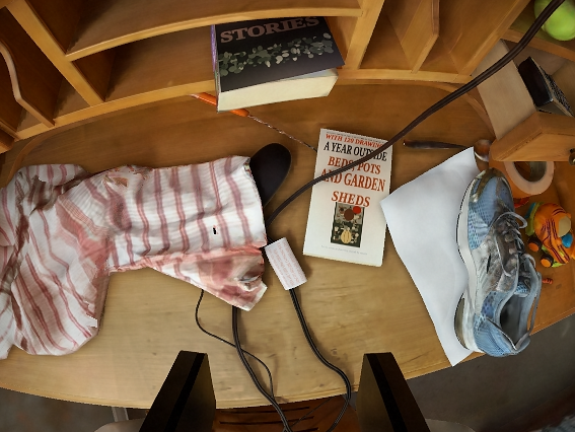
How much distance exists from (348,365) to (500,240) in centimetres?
25.9

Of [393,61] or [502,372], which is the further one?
[502,372]

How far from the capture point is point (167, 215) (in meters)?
0.398

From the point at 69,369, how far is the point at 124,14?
47.8 cm

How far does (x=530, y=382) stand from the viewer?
3.328 ft

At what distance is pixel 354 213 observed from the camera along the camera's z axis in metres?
0.401

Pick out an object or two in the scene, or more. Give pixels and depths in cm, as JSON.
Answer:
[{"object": "red striped cloth", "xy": [15, 290], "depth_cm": 33.1}, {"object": "white paper", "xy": [430, 200], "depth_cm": 41.4}, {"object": "blue gray shoe", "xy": [490, 300], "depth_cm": 31.8}, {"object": "dark slender utensil", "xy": [408, 143], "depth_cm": 43.3}]

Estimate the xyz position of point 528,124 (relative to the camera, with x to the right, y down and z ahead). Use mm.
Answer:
(227, -88, 219)

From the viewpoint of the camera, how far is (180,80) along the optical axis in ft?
0.922

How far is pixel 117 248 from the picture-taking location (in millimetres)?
388

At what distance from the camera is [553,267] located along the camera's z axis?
0.412 m

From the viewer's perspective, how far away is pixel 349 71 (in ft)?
0.966

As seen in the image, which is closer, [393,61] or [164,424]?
[164,424]

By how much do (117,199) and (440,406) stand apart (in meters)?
1.345

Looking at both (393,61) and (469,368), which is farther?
(469,368)

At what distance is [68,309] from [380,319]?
0.441 m

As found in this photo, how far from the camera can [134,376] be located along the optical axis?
1.166 feet

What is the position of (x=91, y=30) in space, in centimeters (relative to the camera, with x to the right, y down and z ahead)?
(-17.2, -16.5, 19.9)
